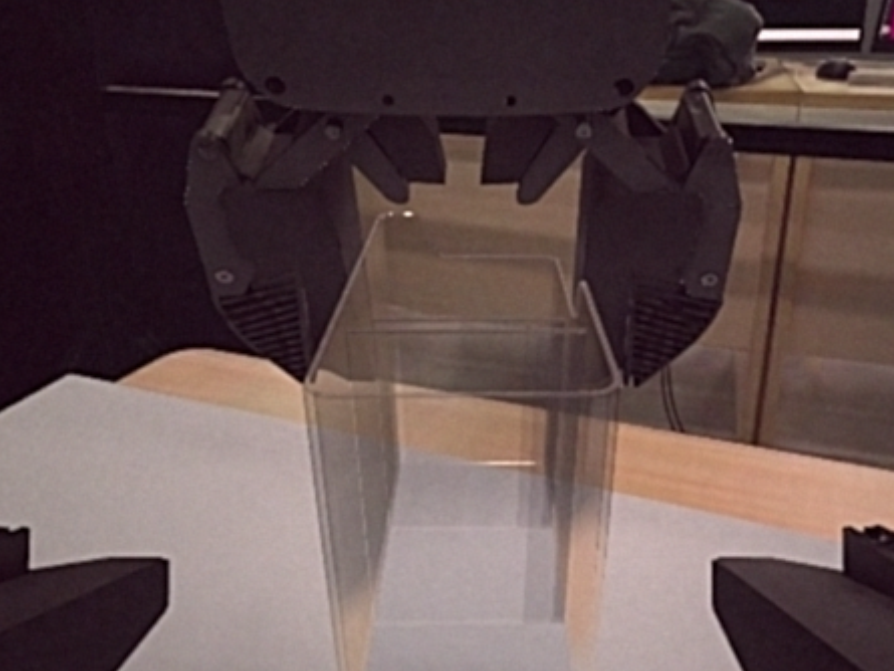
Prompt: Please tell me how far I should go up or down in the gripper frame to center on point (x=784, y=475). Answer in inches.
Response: Down: 2.3 inches

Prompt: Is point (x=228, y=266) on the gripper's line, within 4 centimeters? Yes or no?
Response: No

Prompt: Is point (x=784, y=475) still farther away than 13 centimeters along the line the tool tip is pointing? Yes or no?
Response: Yes

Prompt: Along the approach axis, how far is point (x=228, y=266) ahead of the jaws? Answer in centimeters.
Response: 6.2 centimeters

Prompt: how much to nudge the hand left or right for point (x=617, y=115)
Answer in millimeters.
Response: Right: 36 millimeters

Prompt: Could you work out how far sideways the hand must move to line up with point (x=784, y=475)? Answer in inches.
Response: Right: 6.7 inches

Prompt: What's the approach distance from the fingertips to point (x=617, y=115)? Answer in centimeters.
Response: 3.9 centimeters

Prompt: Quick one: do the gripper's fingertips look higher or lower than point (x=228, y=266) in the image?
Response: Lower

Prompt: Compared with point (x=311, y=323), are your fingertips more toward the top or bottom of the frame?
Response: Bottom

